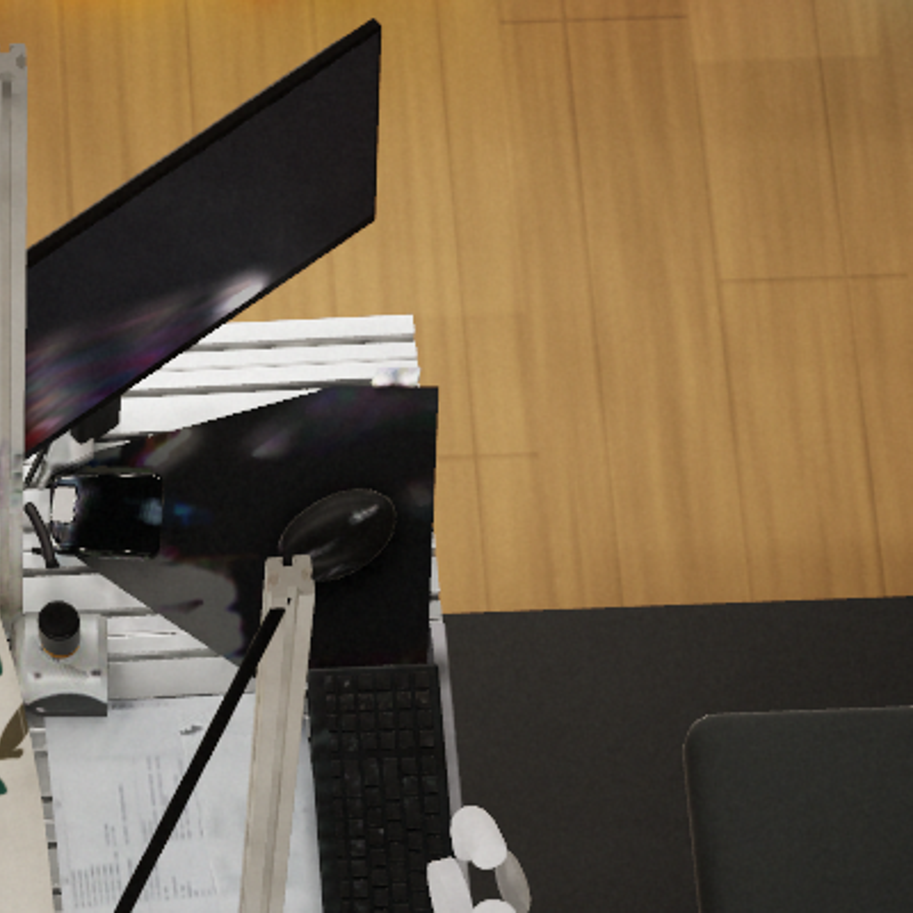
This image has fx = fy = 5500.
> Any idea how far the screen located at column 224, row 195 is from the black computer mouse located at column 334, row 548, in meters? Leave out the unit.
0.36
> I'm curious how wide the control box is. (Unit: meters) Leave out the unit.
0.08
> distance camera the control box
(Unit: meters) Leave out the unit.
4.38
